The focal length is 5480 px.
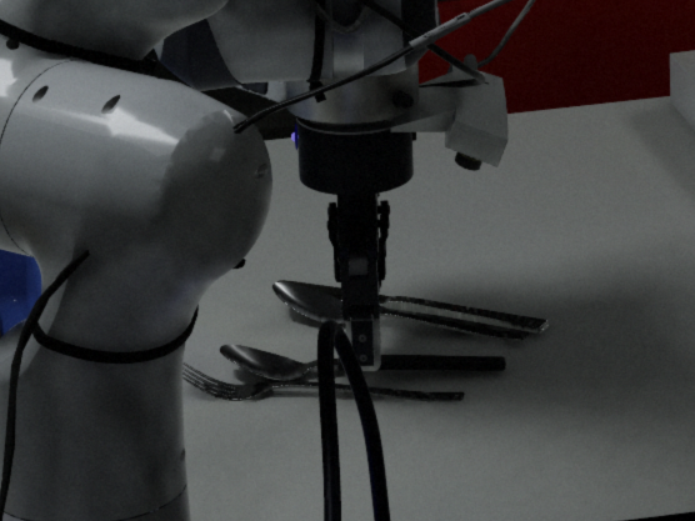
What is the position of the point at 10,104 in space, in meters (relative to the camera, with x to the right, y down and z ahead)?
(-0.181, -0.084, 2.940)

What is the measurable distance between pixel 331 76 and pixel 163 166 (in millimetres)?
589

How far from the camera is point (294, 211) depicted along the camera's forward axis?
3.94 meters

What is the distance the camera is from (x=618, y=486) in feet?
11.36

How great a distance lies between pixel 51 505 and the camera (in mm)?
2994

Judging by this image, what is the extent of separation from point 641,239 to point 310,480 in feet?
1.52

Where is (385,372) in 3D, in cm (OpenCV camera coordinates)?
(2.5, 7.5, 365.0)

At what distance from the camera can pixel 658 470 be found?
3.48 meters

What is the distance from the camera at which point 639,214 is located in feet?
12.81

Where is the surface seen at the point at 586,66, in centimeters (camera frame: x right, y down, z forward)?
(18.9, -15.3, 432.5)

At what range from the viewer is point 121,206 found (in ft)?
9.47

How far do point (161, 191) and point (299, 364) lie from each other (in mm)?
791

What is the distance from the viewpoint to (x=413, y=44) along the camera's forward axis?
289.9 centimetres

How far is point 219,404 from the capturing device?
361.1 centimetres

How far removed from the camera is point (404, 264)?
12.574 ft
